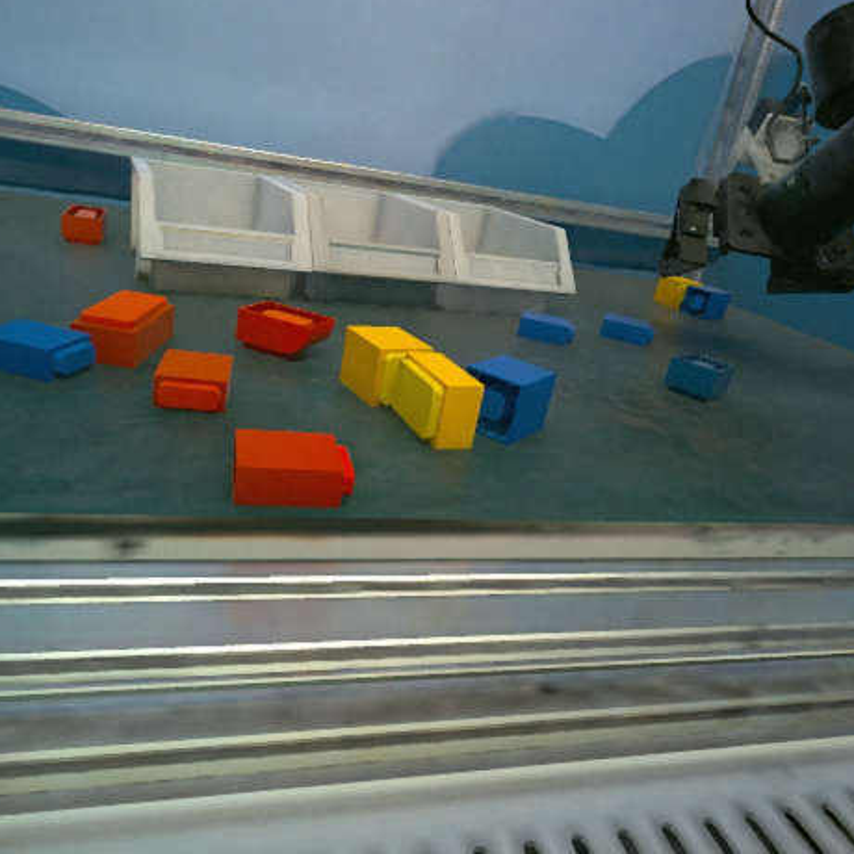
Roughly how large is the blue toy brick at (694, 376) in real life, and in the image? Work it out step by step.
True size ≈ 4.3 cm
Edge pixels: (668, 368), (727, 387)
Size in pixels = √((727 - 668)² + (387 - 368)²) = 62 px
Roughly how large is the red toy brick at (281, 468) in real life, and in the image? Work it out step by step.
True size ≈ 4.5 cm
Edge pixels: (232, 467), (354, 470)
Size in pixels = √((354 - 232)² + (470 - 467)²) = 122 px
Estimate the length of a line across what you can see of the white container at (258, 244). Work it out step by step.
True size ≈ 12.8 cm
Edge pixels: (132, 222), (309, 234)
Size in pixels = √((309 - 132)² + (234 - 222)²) = 177 px
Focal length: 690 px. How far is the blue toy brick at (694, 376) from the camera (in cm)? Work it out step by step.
Distance = focal length · true size / size in pixels = 690 · 4.3 / 62 = 47.9 cm
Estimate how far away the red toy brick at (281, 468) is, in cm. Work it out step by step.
Distance = focal length · true size / size in pixels = 690 · 4.5 / 122 = 25.5 cm
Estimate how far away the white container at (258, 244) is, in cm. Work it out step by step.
Distance = focal length · true size / size in pixels = 690 · 12.8 / 177 = 49.9 cm
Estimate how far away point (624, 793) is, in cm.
15.8
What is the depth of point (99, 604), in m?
0.191
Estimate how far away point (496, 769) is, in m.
0.159
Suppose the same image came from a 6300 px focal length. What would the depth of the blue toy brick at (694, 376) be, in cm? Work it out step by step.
Distance = focal length · true size / size in pixels = 6300 · 4.3 / 62 = 436.9 cm
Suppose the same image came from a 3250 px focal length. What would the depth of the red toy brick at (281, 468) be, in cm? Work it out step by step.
Distance = focal length · true size / size in pixels = 3250 · 4.5 / 122 = 119.9 cm
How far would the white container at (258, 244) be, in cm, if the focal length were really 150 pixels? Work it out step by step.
Distance = focal length · true size / size in pixels = 150 · 12.8 / 177 = 10.8 cm
